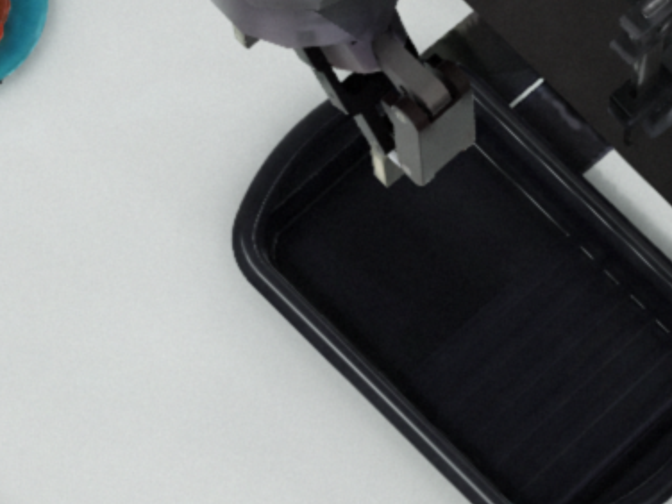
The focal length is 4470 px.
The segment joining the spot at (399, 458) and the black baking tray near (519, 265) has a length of 11 cm.
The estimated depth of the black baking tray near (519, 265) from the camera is 217 cm.
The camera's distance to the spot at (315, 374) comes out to 216 cm.
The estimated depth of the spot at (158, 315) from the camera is 217 cm.
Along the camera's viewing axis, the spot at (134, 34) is 222 cm out.
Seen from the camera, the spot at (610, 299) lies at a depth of 217 cm.
